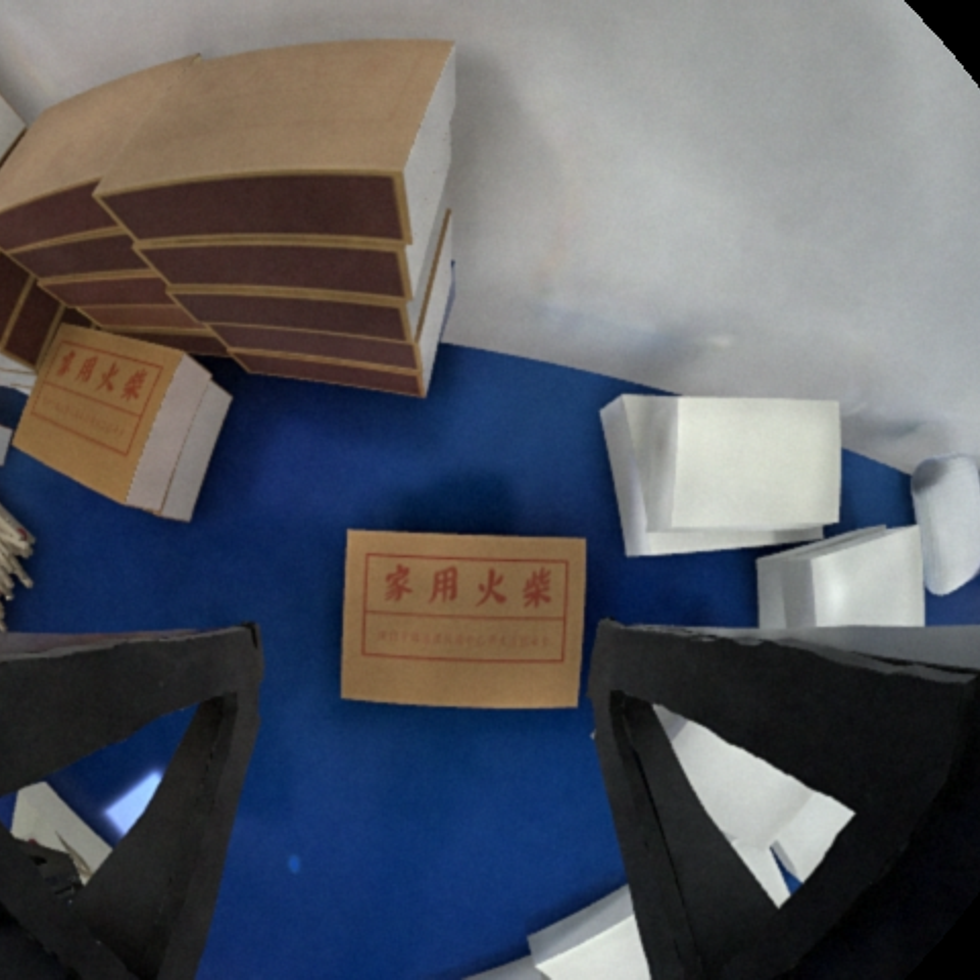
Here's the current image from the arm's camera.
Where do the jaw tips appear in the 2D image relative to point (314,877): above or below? The jaw tips appear above point (314,877) in the 2D image.
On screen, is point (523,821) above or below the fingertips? In the image, point (523,821) is below the fingertips.
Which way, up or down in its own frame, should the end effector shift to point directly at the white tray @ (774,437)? Move up.
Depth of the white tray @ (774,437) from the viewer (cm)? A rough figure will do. I'd estimate 8 cm.
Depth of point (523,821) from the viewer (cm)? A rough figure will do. I'd estimate 10 cm.
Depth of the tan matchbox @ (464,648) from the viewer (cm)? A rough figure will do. I'd estimate 9 cm.
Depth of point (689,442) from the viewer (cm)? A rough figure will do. I'd estimate 8 cm.
